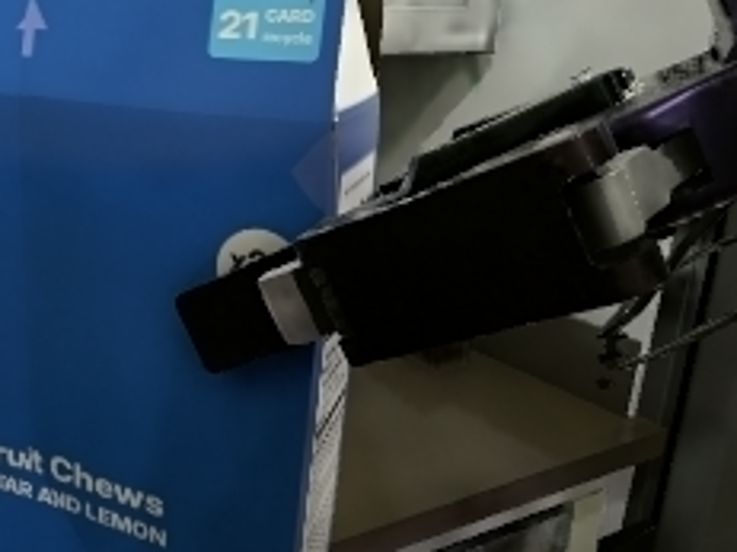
Depth estimate for the point at (425, 432), please. 115.8 cm
How far away does the point at (693, 43) sit from the point where this was shot? 114.2 cm
From where this photo was taken, how far away is the point at (719, 298)? 121.0 cm
Camera-to-point at (355, 186) range? 22.2 cm
Which sits in front relative to the camera, the point at (17, 27) or the point at (585, 215)? the point at (585, 215)
More than 50 cm between the camera and the point at (646, 368)? (yes/no) yes
how far away is the point at (693, 43) from the point at (719, 298) 30.5 cm
